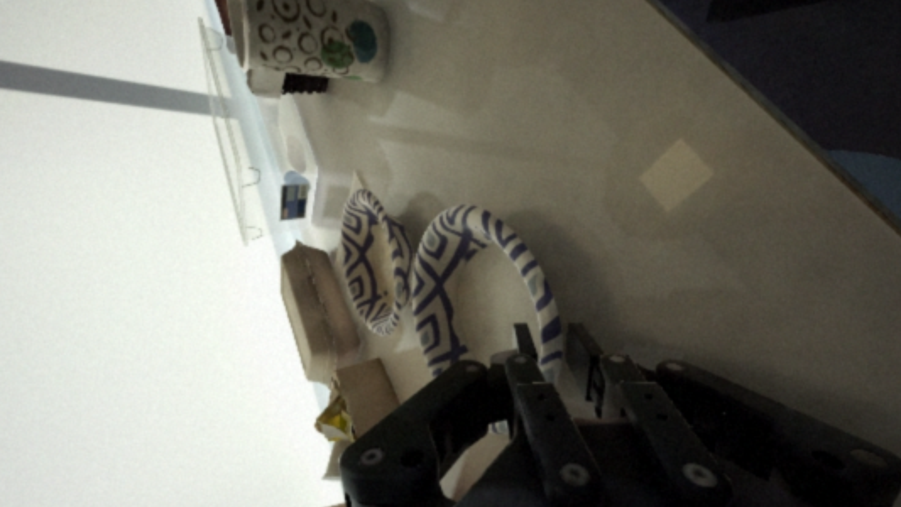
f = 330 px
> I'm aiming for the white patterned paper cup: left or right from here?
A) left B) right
A) left
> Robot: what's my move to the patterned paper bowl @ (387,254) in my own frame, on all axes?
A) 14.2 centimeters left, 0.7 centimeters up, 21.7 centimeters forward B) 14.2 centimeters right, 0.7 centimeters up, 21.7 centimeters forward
A) 14.2 centimeters left, 0.7 centimeters up, 21.7 centimeters forward
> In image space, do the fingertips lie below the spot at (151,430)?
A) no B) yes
A) no
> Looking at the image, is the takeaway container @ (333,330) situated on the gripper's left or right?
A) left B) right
A) left
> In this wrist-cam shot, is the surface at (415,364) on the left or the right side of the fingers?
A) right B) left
B) left
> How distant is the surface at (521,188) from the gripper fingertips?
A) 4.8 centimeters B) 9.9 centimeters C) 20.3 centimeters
B) 9.9 centimeters
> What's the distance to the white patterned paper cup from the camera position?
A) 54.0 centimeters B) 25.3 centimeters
B) 25.3 centimeters
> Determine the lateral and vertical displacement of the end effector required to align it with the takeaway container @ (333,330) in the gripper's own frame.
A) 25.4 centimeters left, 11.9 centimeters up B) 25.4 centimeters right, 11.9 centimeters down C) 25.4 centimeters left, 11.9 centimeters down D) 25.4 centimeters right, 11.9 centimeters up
C) 25.4 centimeters left, 11.9 centimeters down
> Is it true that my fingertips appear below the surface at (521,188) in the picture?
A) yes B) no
A) yes
